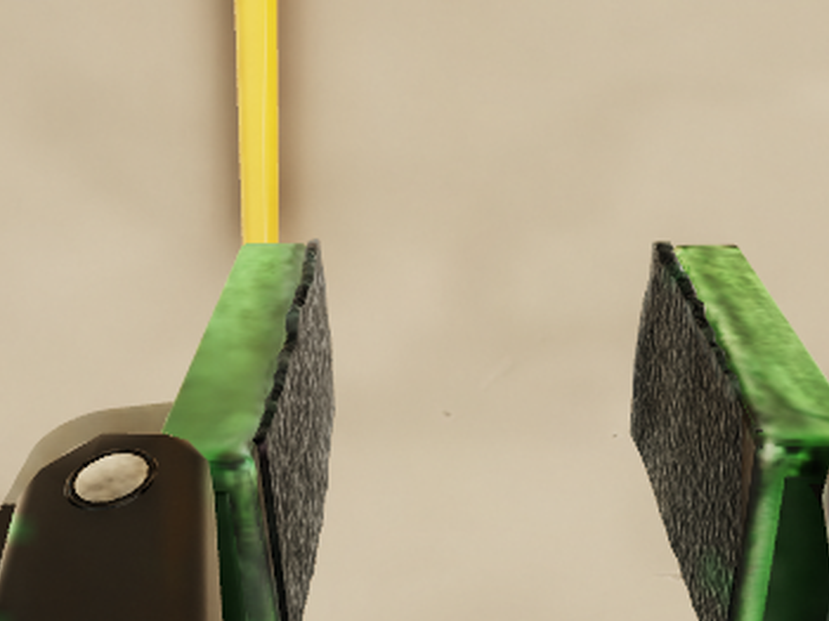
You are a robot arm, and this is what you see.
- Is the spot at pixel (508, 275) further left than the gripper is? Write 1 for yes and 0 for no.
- 0
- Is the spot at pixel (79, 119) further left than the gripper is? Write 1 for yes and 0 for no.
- 1
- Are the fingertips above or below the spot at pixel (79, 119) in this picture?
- Below.
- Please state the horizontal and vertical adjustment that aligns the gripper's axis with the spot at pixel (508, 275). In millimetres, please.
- 10 mm right; 36 mm down.
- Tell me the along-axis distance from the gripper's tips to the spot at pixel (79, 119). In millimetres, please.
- About 76 mm.
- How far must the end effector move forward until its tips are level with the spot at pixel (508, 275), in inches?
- About 3.4 in.
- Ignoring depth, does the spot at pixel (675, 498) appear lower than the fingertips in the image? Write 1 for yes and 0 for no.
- 1.
